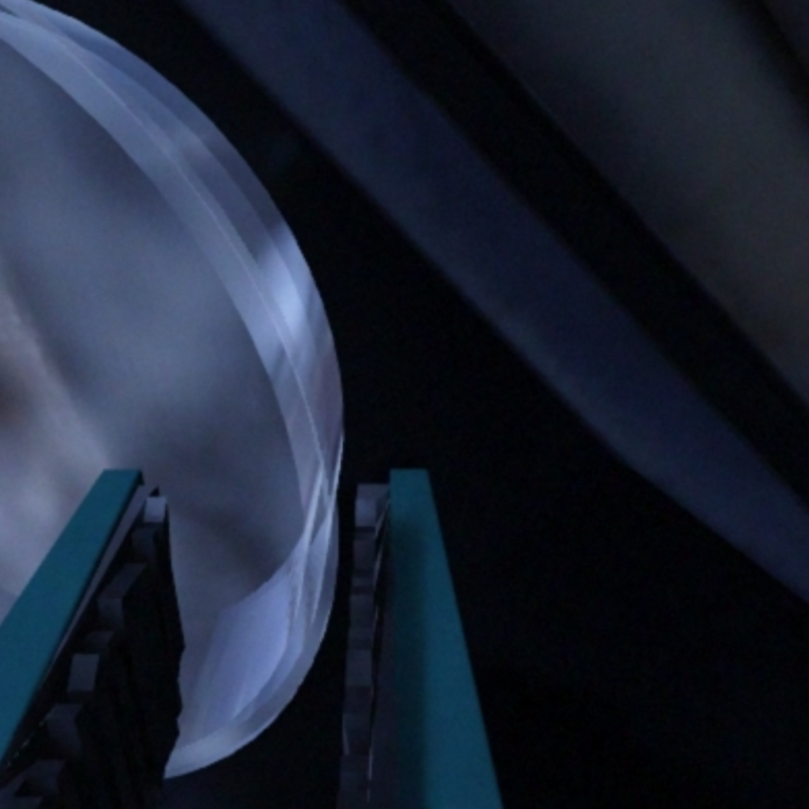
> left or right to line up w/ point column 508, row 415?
right
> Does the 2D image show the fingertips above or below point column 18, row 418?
below
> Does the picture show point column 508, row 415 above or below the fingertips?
above
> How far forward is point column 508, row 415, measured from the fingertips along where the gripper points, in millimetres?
35
